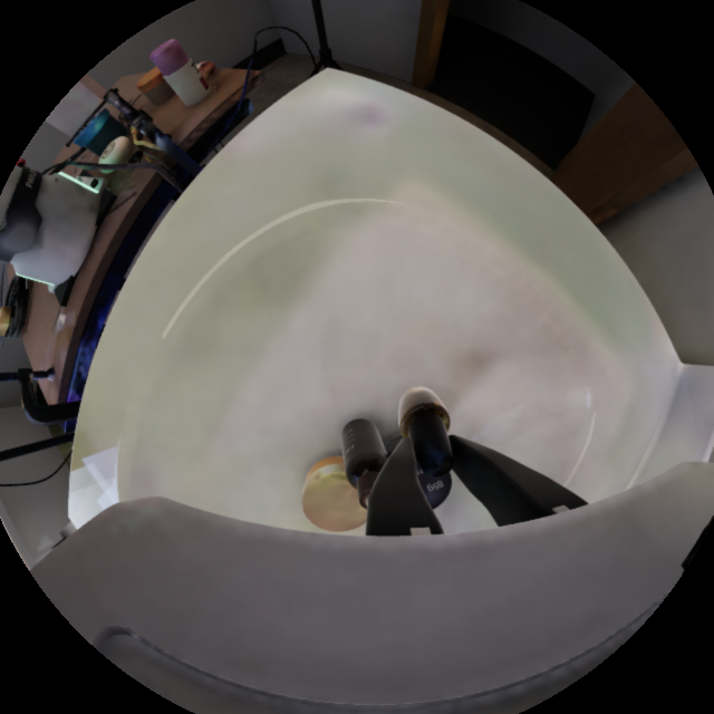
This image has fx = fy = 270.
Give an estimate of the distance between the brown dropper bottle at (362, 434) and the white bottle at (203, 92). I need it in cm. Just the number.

46.2

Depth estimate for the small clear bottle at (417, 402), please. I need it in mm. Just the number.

158

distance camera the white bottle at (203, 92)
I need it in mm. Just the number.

186

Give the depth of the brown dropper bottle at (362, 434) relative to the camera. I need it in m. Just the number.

0.227

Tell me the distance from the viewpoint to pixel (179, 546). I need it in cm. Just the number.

3.5

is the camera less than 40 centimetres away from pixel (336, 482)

Yes.

